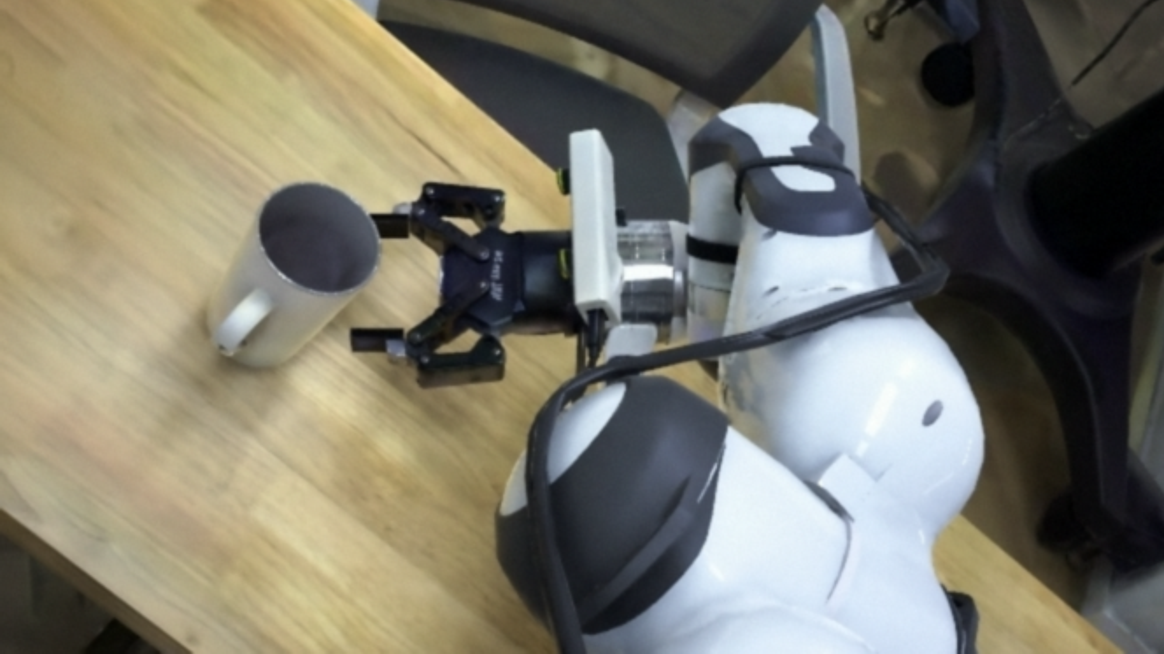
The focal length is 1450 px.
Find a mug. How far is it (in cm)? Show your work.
Location: (290, 293)
Edge pixels: (236, 247), (344, 306)
Size in pixels = √((344 - 236)² + (306 - 247)²) = 123 px
True size ≈ 8.0 cm
Depth = focal length × true size / size in pixels = 1450 × 8.0 / 123 = 94.3 cm
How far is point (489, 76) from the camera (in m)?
1.585
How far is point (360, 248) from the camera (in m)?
0.970
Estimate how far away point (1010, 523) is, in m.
2.371
